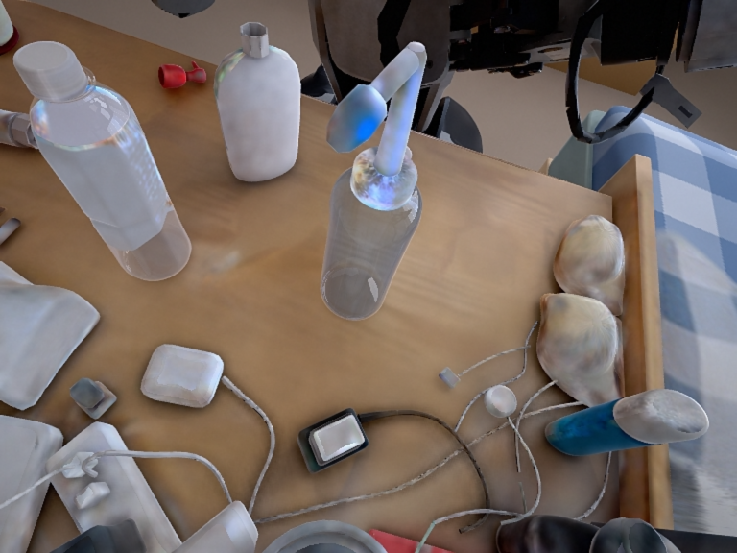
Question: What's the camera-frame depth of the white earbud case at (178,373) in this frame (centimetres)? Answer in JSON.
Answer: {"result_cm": 32.8}

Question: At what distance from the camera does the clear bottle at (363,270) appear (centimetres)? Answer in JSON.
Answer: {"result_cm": 31.2}

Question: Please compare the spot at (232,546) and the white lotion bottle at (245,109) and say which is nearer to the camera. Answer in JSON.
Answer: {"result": "spot at (232,546)"}

